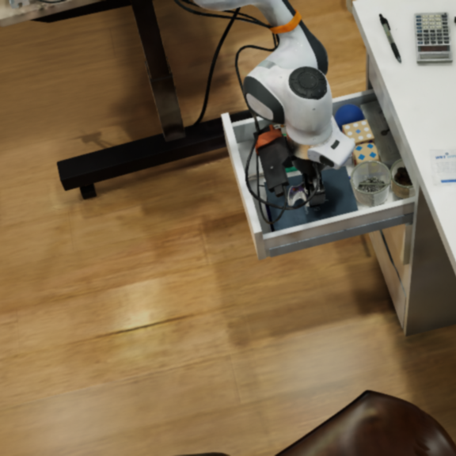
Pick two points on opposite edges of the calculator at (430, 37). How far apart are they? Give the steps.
Actual size ≈ 7.2 cm
Edges: (415, 39), (451, 36)
Apparent size = √((451 − 415)² + (39 − 36)²) = 36 px
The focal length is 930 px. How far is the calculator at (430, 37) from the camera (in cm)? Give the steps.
Depth = focal length × actual size / apparent size = 930 × 7.2 / 36 = 186.0 cm
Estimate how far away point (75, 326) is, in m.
2.434
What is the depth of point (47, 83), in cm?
292.7
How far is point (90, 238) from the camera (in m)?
2.585
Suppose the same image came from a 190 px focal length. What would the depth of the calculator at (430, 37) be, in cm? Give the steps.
Depth = focal length × actual size / apparent size = 190 × 7.2 / 36 = 38.0 cm
